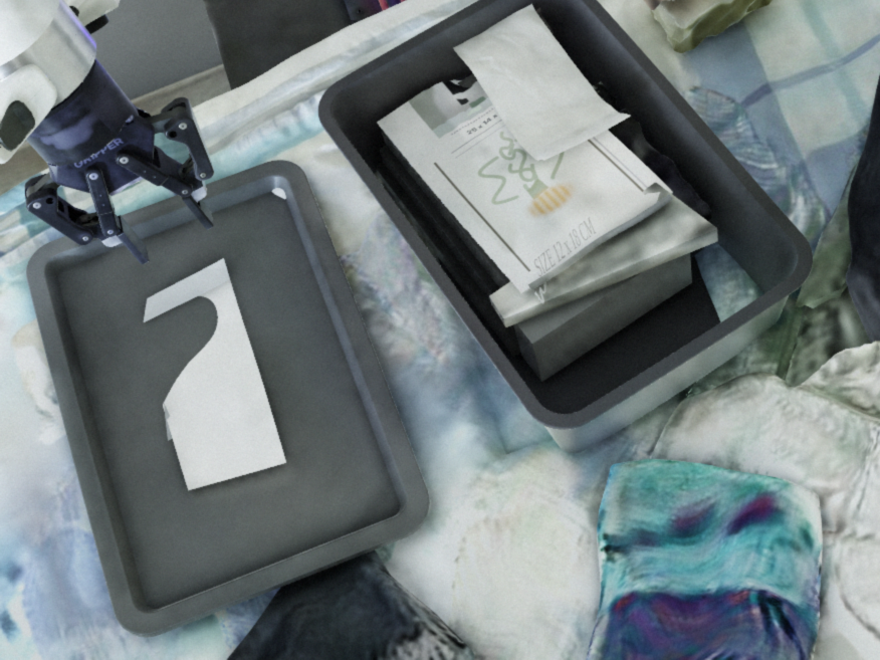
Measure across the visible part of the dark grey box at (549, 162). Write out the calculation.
True span ≈ 37.0 cm
Edges: (446, 18), (703, 376)
Span in the image = √((703 − 446)² + (376 − 18)²) = 441 px
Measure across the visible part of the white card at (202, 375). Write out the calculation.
True span ≈ 7.0 cm
Edges: (172, 385), (254, 360)
Span in the image = √((254 − 172)² + (385 − 360)²) = 86 px
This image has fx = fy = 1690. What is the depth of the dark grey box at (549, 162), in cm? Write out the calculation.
Distance from the camera = focal length × true span / span in the image = 1690 × 37.0 / 441 = 141.8 cm
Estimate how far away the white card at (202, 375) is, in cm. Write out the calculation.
Distance from the camera = focal length × true span / span in the image = 1690 × 7.0 / 86 = 137.6 cm
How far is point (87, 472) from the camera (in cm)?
133.3
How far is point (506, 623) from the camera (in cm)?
125.5
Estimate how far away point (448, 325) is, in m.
1.391
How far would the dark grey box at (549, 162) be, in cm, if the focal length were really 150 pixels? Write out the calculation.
Distance from the camera = focal length × true span / span in the image = 150 × 37.0 / 441 = 12.6 cm
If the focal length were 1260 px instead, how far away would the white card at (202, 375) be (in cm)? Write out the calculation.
Distance from the camera = focal length × true span / span in the image = 1260 × 7.0 / 86 = 102.6 cm
